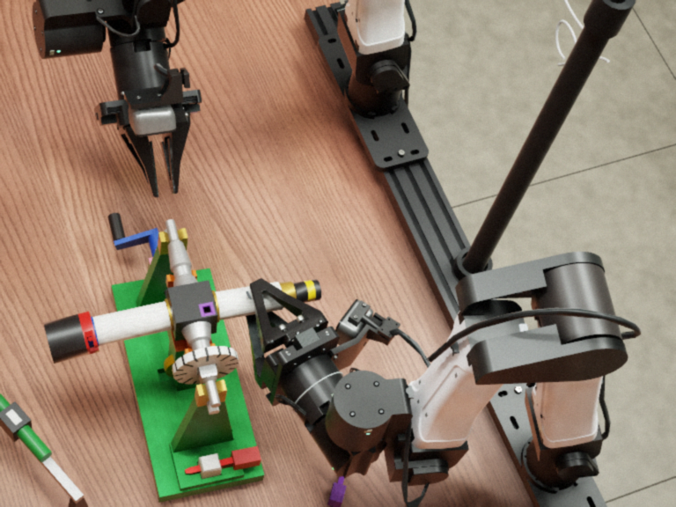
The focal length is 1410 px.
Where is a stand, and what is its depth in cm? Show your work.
Position in the image: (213, 437)
Opposite edges: (171, 441), (231, 429)
Span in the image = √((231 - 171)² + (441 - 429)²) = 61 px
True span ≈ 6.4 cm
Distance from the camera = focal length · true span / span in the image = 1410 · 6.4 / 61 = 147.9 cm
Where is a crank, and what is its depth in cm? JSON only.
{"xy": [136, 238], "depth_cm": 155.7}
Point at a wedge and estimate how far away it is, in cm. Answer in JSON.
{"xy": [245, 456], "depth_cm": 146.4}
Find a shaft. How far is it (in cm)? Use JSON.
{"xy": [184, 300], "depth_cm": 138.4}
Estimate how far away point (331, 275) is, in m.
1.635
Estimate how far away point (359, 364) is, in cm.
158.4
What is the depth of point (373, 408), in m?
1.270
